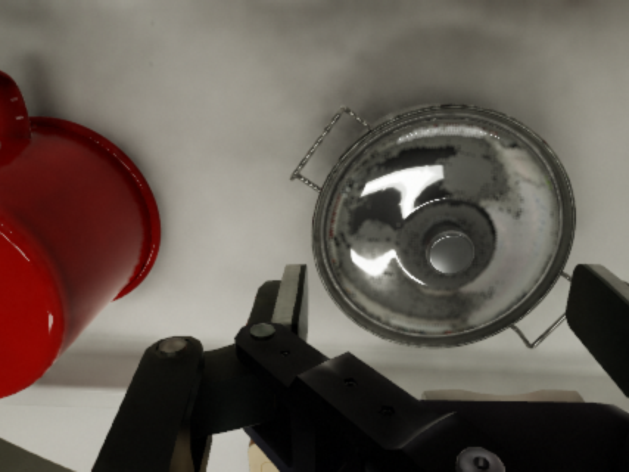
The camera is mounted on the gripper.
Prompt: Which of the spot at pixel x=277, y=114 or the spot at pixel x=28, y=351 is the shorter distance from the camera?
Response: the spot at pixel x=28, y=351

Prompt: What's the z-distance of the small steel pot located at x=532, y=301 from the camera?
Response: approx. 200 mm

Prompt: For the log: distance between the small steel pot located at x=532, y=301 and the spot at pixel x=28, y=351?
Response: approx. 183 mm

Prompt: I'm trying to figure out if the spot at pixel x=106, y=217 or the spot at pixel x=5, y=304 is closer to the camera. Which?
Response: the spot at pixel x=5, y=304

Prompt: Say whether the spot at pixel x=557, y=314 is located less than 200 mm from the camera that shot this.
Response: no

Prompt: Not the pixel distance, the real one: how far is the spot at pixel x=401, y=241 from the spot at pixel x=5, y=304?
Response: approx. 131 mm

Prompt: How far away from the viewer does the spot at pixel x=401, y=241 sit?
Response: approx. 183 mm

